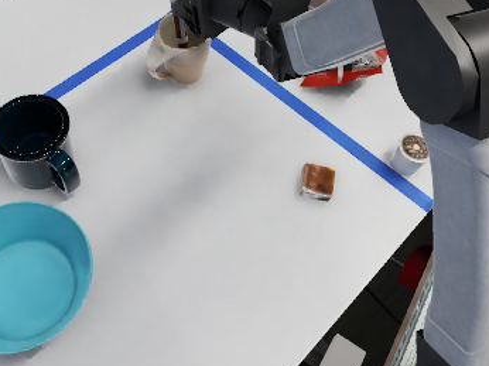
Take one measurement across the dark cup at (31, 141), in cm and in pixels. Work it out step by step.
Real size ≈ 12.9 cm
Endpoints: (23, 94), (40, 189)
Size in the image = sqrt((40 - 23)^2 + (189 - 94)^2) = 97 px
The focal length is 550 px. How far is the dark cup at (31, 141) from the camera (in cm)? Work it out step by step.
Distance = focal length * real size / size in the image = 550 * 12.9 / 97 = 73.1 cm
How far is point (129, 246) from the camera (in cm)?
71.2
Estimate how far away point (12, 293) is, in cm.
66.9
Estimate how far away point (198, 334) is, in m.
0.647
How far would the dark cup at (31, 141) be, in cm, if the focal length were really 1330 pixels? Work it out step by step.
Distance = focal length * real size / size in the image = 1330 * 12.9 / 97 = 176.9 cm
